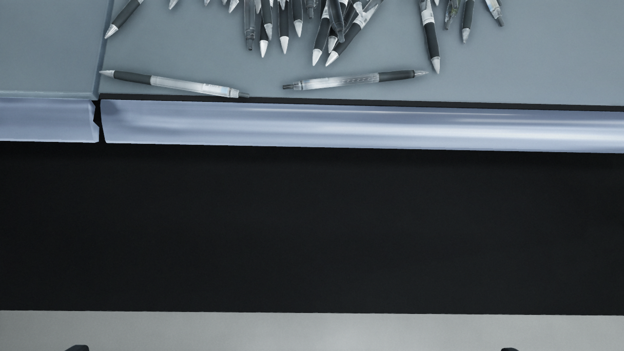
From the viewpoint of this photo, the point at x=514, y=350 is 10cm away.
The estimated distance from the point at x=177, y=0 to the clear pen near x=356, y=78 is 19cm.
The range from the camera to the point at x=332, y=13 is 41cm.
